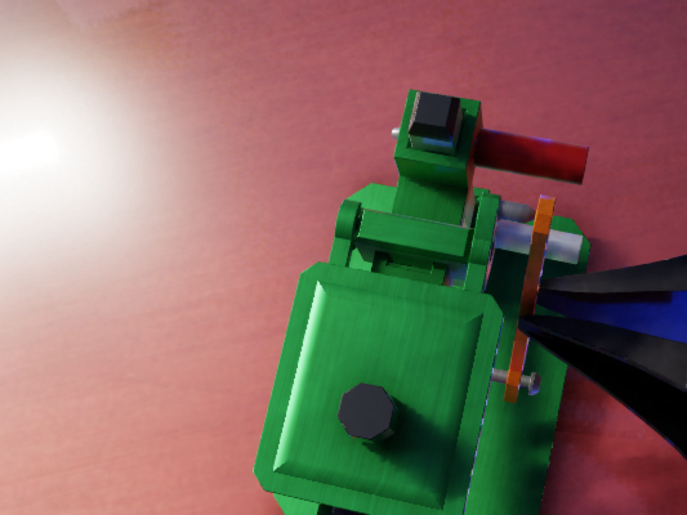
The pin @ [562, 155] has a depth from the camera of 15.3 inches.
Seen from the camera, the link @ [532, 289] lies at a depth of 15.7 inches.
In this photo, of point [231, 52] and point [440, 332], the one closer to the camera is point [440, 332].
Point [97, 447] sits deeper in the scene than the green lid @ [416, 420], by 7.0 inches.
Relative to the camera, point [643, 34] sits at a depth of 21.9 inches.
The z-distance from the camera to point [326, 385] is 14.6 inches.
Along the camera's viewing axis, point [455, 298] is 14.8 inches out.
